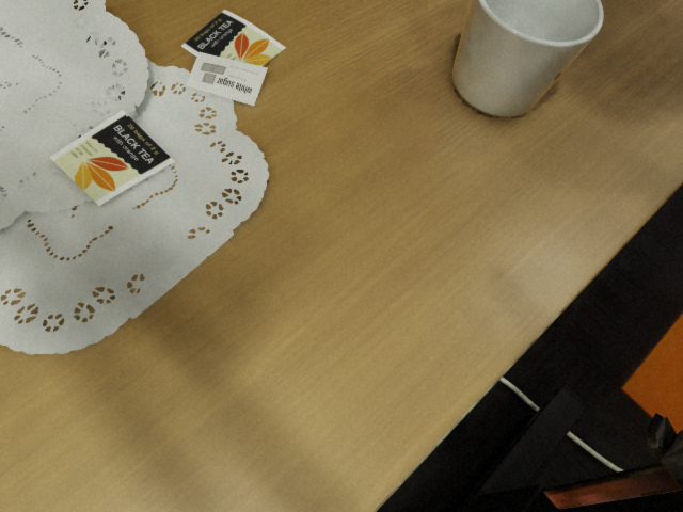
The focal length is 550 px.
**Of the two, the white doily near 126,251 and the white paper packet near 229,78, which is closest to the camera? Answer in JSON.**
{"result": "white doily"}

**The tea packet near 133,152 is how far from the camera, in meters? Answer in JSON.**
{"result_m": 0.385}

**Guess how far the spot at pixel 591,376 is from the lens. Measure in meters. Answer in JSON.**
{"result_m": 1.167}

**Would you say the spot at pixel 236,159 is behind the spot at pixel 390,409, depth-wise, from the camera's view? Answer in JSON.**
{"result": true}

